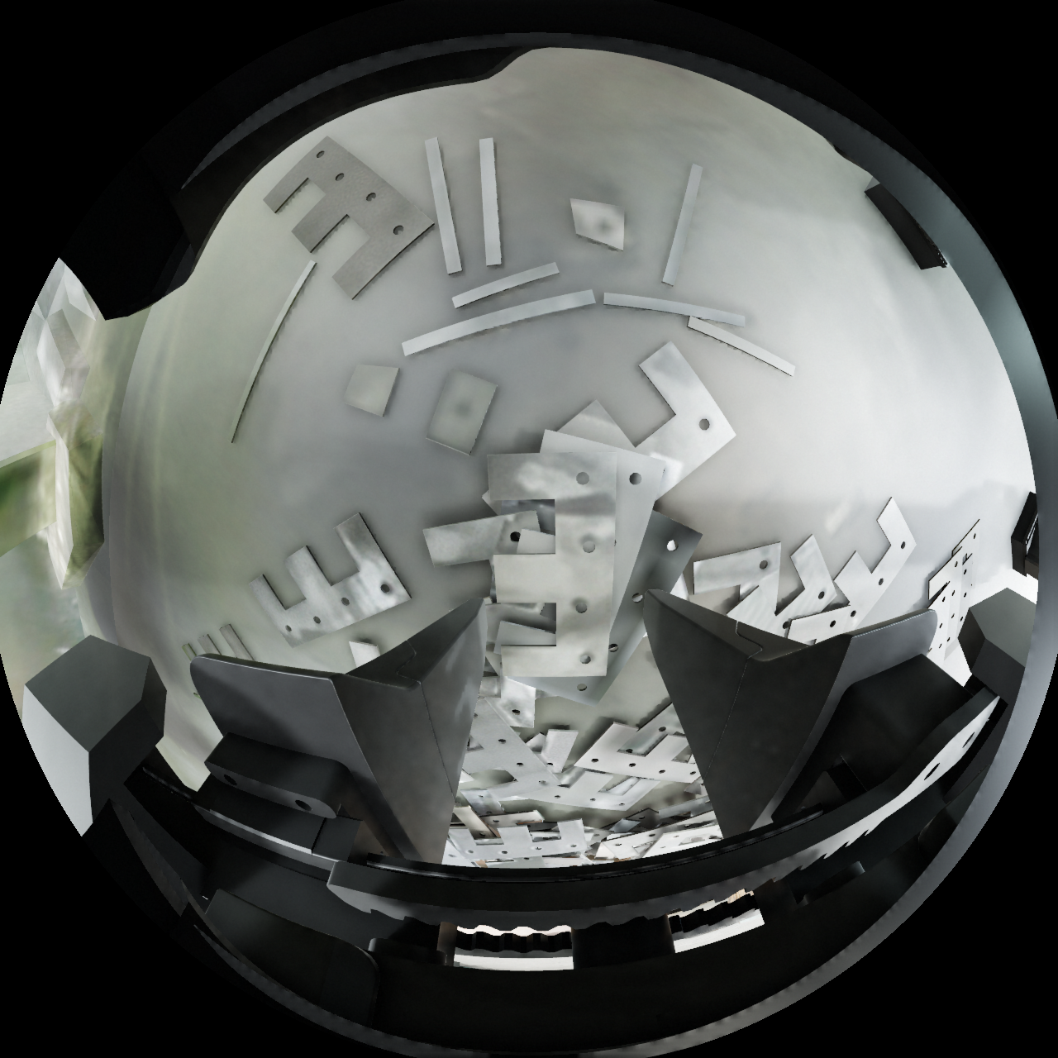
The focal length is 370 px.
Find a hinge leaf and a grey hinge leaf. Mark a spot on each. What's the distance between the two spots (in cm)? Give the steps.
Hinge leaf: at (630, 540), depth ≈ 14.8 cm
Grey hinge leaf: at (569, 581), depth ≈ 15.2 cm
Difference across the image ≈ 3.0 cm
Depth difference = 15.2 - 14.8 = 0.4 cm
Straight-line distance = √(difference across the image² + depth difference²) = √(3.0² + 0.4²) = 3.0 cm
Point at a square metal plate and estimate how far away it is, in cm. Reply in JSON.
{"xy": [371, 378], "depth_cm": 14.1}
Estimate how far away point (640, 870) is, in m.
0.032
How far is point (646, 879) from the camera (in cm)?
2.2
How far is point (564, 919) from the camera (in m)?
0.021
